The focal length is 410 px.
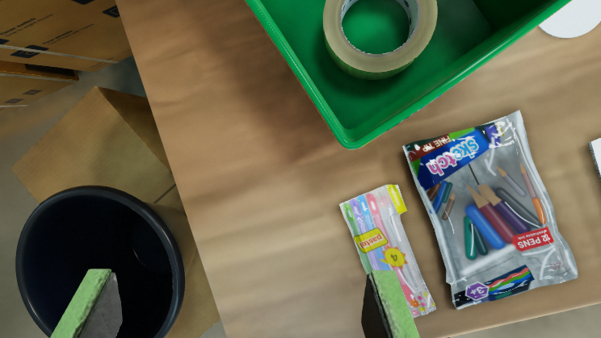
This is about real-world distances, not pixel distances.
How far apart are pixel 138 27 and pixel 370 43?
0.935 ft

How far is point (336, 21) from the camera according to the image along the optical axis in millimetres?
428

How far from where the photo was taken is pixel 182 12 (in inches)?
19.38

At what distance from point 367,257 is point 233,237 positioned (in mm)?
165

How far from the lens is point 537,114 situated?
1.531 ft

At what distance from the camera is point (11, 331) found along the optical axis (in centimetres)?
130.7

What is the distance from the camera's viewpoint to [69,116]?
0.782 meters

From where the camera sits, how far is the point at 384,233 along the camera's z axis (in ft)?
1.562

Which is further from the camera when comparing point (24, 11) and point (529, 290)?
point (24, 11)

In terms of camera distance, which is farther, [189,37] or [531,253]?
[189,37]

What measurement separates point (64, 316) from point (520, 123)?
468 millimetres

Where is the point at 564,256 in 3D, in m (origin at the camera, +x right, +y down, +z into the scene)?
(0.278, 0.094, 0.456)

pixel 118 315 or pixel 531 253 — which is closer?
pixel 118 315

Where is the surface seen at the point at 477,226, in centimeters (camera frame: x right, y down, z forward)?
(19.1, 6.3, 45.8)

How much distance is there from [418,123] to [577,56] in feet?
0.571

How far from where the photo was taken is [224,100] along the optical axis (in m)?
0.494

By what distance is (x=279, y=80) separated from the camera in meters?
0.487

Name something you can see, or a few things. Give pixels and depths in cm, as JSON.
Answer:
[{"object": "small pastel pen pack", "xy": [380, 211], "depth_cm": 47.4}, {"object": "thick yellowish tape roll", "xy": [342, 52], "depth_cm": 42.9}, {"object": "large pen pack", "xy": [501, 185], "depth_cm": 45.3}]
